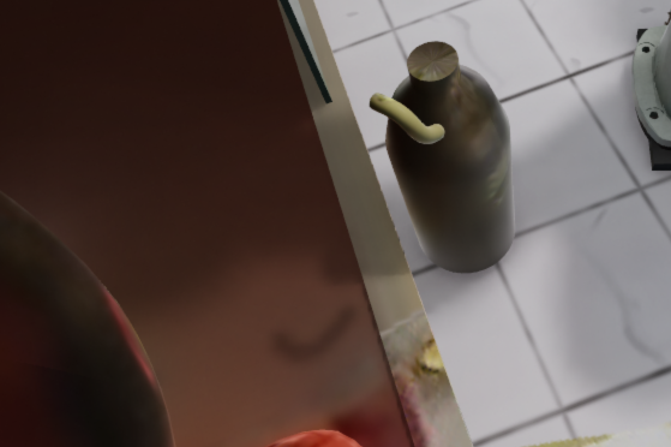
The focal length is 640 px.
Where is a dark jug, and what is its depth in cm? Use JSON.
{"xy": [429, 124], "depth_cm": 40.8}
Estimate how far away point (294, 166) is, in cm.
56.6
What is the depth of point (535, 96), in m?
0.660
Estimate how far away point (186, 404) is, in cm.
47.1
